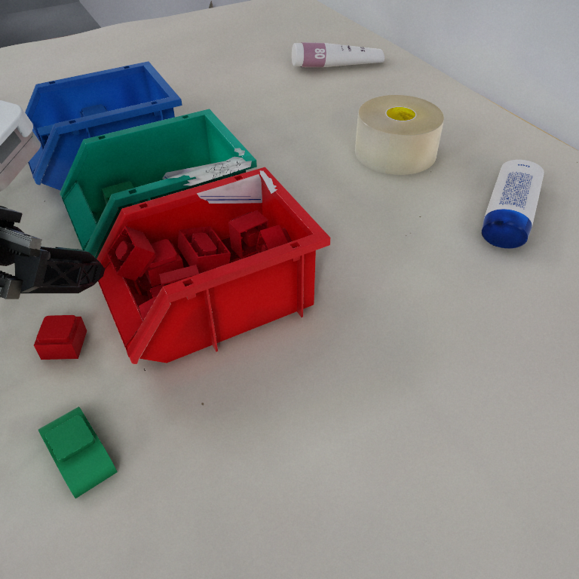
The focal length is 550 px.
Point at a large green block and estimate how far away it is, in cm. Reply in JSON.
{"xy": [93, 467], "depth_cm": 37.3}
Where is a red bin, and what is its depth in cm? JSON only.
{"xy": [250, 298], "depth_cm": 45.2}
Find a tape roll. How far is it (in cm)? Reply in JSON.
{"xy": [402, 133], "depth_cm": 61.4}
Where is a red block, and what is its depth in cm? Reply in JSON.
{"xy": [50, 344], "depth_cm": 44.3}
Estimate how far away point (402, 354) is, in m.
0.457
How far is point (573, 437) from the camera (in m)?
0.401
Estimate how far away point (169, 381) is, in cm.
43.9
